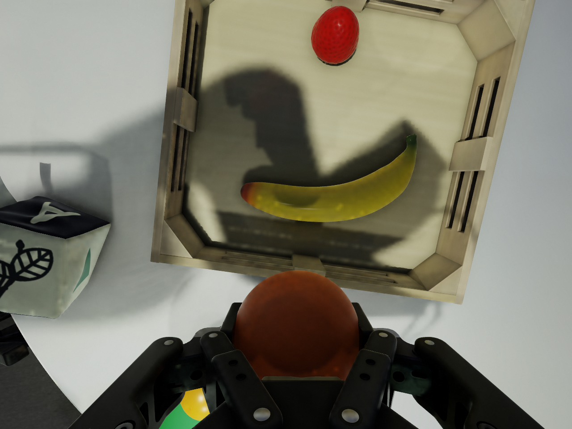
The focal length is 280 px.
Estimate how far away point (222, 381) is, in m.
0.10
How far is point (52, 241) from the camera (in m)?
0.23
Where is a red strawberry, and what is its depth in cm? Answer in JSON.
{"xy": [327, 32], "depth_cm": 24.6}
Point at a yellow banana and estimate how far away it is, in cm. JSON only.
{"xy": [397, 178], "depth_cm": 27.0}
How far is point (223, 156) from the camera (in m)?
0.30
